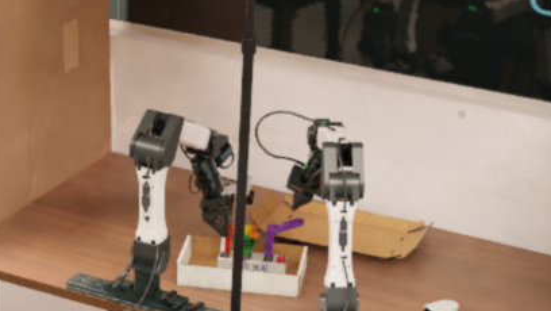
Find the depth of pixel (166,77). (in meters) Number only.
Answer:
4.72
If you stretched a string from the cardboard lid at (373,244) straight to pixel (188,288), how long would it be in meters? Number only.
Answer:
0.56
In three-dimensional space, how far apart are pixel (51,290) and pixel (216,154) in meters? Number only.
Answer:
0.52
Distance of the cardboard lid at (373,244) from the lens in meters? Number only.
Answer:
4.38
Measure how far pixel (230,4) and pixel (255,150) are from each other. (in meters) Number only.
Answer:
0.41
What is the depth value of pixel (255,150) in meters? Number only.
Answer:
4.67
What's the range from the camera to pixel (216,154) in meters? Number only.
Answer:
4.10
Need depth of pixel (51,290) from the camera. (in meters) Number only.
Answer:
4.08
